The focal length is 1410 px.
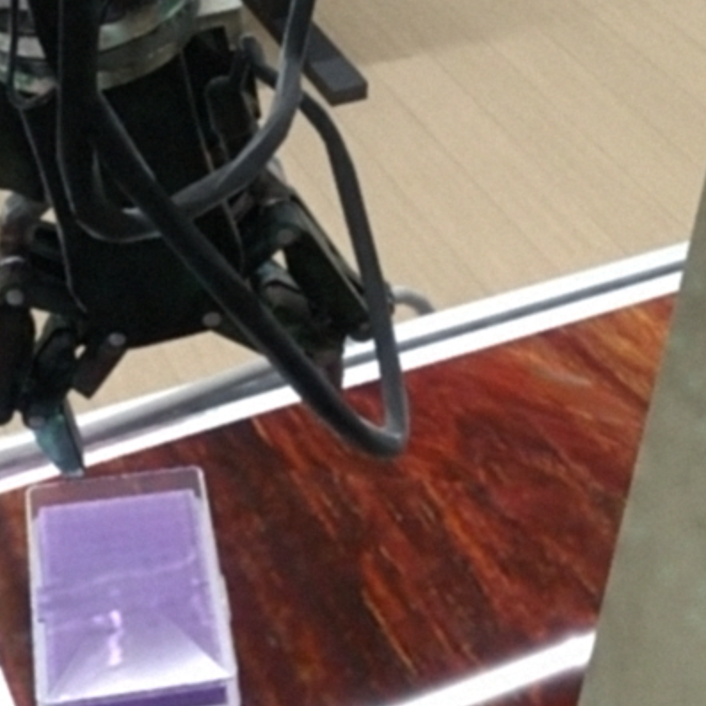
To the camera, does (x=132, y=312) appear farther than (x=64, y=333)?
No

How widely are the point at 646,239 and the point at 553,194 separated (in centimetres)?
16.9

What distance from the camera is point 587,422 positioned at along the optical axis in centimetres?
80.2

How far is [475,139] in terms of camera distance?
2.36 meters

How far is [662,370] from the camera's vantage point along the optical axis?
392 millimetres

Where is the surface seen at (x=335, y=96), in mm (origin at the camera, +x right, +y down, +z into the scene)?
(-30, -440, 2405)

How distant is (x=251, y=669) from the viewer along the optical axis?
26.32 inches

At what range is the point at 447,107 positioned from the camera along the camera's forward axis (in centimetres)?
243.2

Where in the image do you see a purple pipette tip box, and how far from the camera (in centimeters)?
(160, 642), 60.4 centimeters

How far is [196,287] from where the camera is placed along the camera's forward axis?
1.526 feet

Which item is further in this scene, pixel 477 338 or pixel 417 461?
pixel 477 338

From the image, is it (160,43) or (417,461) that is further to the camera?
(417,461)

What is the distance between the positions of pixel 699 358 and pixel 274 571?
0.38 m

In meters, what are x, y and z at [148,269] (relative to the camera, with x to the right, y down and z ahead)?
(-0.067, -0.027, 0.455)

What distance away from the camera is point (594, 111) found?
2440mm

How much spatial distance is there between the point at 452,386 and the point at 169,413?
0.16 m

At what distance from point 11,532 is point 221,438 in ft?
0.41

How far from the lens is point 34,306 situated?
1.524ft
